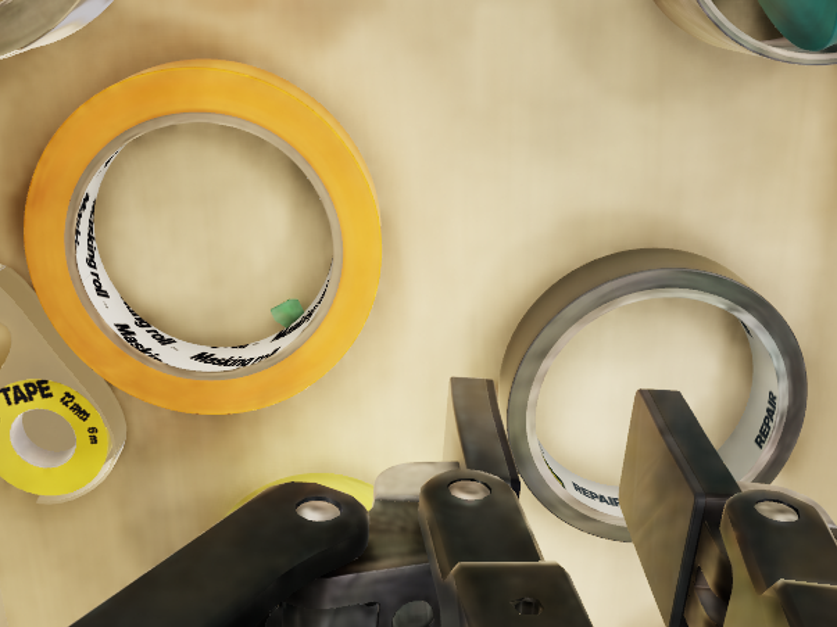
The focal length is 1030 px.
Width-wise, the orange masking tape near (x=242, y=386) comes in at 10.5 centimetres.
